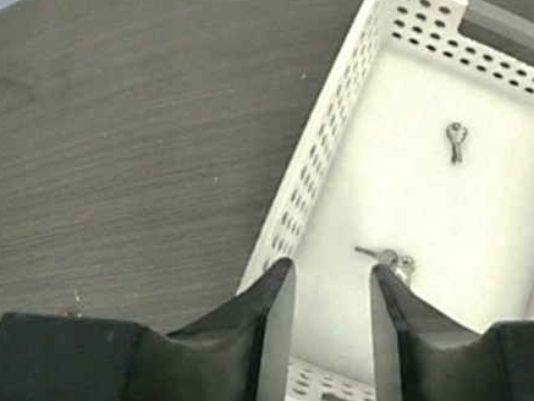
Robot hand: nearer to the white plastic basket at column 383, row 146 or to the spot at column 310, row 308? Answer: The spot at column 310, row 308 — that one's closer.
